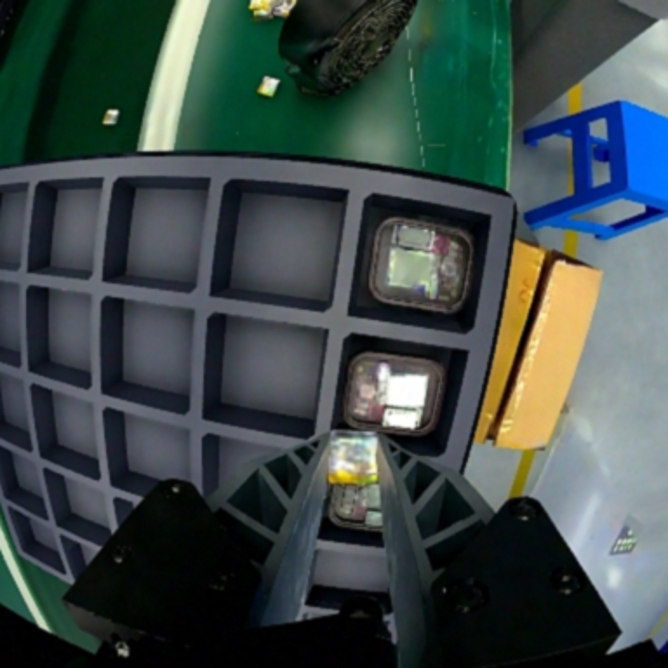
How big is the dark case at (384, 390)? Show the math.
True size ≈ 4.3 cm
Edge pixels: (344, 385), (443, 399)
Apparent size = √((443 - 344)² + (399 - 385)²) = 100 px
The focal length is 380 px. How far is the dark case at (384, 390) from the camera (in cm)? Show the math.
Depth = focal length · true size / apparent size = 380 · 4.3 / 100 = 16.3 cm
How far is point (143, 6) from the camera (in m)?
0.305
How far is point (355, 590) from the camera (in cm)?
19.1
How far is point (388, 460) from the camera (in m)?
0.091
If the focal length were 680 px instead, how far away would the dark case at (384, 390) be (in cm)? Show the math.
Depth = focal length · true size / apparent size = 680 · 4.3 / 100 = 29.2 cm
